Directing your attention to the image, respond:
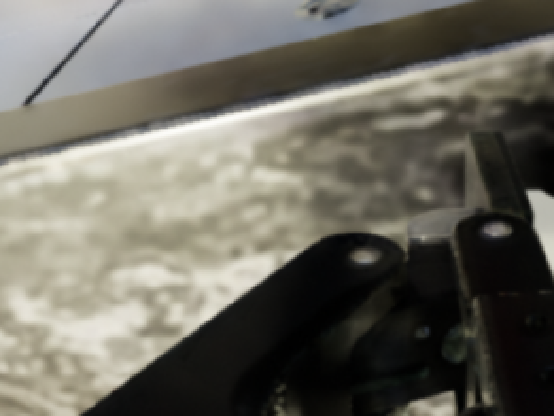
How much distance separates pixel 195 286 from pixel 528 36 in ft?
0.273

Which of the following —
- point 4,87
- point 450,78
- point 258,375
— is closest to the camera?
point 258,375

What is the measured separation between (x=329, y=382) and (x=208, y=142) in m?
0.077

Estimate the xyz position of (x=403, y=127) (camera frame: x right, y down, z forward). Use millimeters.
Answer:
(24, -15, 173)

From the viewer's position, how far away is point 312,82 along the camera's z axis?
0.573 feet

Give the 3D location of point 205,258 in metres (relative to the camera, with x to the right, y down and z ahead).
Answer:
(-0.015, 0.010, 0.189)

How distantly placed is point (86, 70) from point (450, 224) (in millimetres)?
180

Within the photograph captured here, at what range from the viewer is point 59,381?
205 millimetres

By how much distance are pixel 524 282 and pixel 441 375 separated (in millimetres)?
20

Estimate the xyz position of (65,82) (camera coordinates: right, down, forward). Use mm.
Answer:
(-65, -39, 285)

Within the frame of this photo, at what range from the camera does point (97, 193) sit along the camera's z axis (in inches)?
7.25

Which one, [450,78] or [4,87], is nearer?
[450,78]

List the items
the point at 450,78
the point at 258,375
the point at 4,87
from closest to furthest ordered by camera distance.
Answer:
1. the point at 258,375
2. the point at 450,78
3. the point at 4,87

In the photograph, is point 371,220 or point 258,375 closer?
point 258,375

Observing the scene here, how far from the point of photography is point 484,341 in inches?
3.76

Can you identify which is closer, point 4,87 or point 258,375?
point 258,375

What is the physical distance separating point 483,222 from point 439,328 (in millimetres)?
16

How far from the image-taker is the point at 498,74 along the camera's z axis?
0.549 feet

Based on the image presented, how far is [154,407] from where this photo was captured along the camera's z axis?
0.321ft

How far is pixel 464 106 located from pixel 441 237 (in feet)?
0.141

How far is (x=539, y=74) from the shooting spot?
0.547 ft

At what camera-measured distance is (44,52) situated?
33.1 cm

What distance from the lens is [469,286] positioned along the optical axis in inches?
4.44
